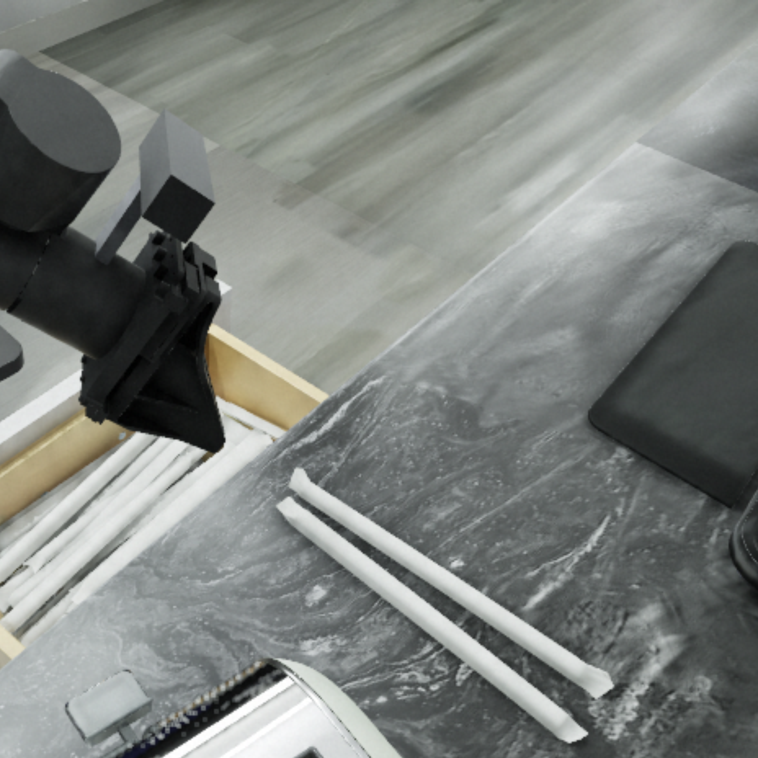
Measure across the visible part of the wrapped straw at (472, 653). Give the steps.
True span ≈ 23.2 cm
Opposite edges: (282, 501), (579, 739)
Span in the image = √((579 − 282)² + (739 − 501)²) = 381 px
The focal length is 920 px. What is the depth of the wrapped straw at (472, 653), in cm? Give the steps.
Depth = focal length × true span / span in the image = 920 × 23.2 / 381 = 56.0 cm
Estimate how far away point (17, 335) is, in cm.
200.5
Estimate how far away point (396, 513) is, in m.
0.63
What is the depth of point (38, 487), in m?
0.77
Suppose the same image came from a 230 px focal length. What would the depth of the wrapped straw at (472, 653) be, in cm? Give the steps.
Depth = focal length × true span / span in the image = 230 × 23.2 / 381 = 14.0 cm
